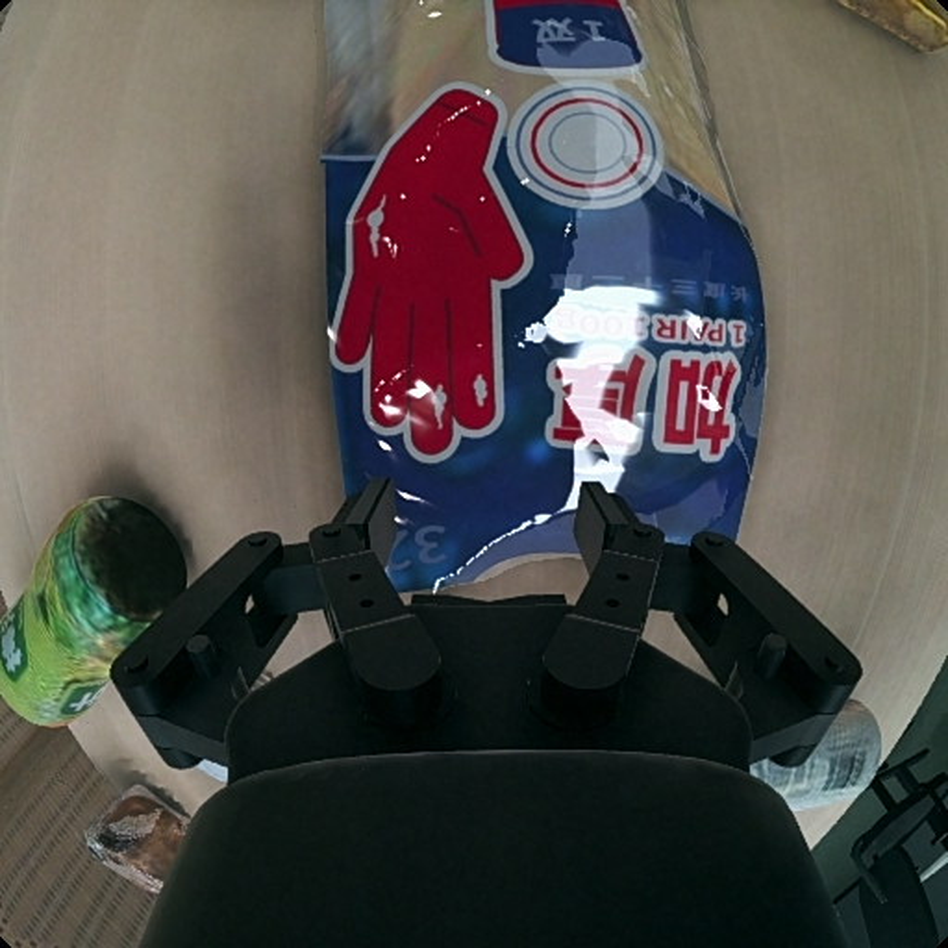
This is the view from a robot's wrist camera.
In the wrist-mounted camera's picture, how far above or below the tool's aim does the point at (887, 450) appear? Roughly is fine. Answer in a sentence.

Viewed through the wrist-mounted camera, the point at (887, 450) is displaced vertically from the gripper's boresight by 0.02 m up.

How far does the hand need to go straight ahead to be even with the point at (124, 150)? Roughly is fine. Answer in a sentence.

The axial distance from the jaws to the point at (124, 150) is 0.02 m.

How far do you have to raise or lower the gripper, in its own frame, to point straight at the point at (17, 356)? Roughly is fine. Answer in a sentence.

In the wrist camera image, the vertical offset of the point at (17, 356) from the gripper's pointing line is 0.07 m up.

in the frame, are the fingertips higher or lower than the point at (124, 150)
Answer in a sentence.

In the frame, the fingertips appear lower than the point at (124, 150).

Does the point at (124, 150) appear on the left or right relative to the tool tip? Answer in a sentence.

The side of the gripper that the point at (124, 150) is on is the left.

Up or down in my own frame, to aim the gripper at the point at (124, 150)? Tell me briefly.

You'd move up.

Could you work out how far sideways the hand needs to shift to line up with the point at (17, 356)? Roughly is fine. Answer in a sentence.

Measured sideways from the fingers, the position of the point at (17, 356) is 0.24 m left.

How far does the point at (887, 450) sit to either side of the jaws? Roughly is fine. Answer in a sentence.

The lateral move that lines the hand up with the point at (887, 450) is 0.19 m right.

